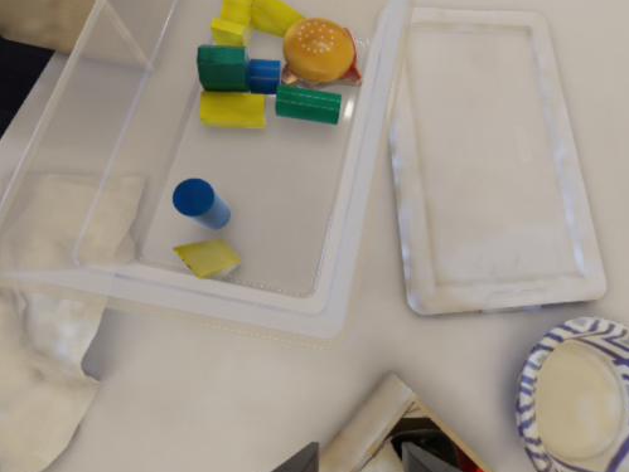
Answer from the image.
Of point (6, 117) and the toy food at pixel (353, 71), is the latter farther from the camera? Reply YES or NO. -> NO
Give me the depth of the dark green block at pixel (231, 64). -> about 285mm
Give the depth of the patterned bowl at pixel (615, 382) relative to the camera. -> about 289mm
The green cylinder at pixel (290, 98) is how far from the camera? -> about 291mm
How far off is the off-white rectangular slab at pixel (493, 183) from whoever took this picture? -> about 314mm
